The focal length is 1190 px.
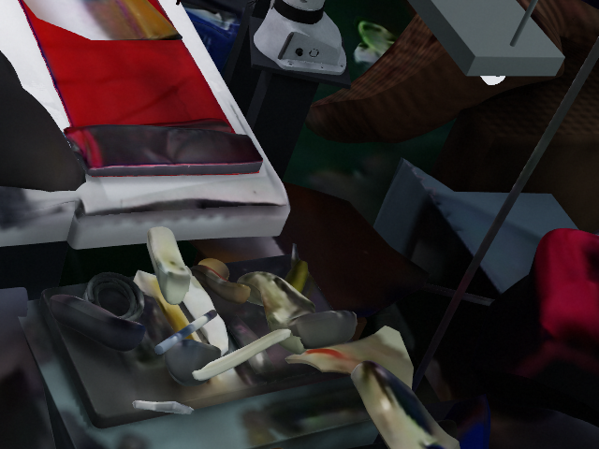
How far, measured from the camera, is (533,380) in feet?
8.300

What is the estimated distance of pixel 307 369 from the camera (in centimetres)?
205.6

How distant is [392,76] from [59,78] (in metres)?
1.070

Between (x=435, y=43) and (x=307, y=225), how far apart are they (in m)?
0.724

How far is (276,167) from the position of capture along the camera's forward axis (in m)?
2.944

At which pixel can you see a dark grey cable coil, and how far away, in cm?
(135, 301), 201.3 cm

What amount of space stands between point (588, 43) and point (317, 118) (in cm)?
79.0

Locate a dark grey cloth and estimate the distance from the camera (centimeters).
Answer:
(124,135), 231.1 centimeters

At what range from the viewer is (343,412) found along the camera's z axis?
2051mm

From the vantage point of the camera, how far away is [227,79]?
10.946 feet

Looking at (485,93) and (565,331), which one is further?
(485,93)

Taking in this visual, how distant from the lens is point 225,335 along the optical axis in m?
2.025

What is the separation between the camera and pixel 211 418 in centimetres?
195.5

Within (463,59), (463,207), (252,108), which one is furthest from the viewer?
(463,207)

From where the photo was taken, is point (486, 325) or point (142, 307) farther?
point (486, 325)

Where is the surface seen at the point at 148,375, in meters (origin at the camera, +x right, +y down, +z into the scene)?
(-0.246, 0.246, 1.938)

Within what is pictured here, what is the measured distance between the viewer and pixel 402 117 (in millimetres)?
3215

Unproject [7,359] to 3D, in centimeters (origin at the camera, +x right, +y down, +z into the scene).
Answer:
(-47.1, 21.8, 192.4)
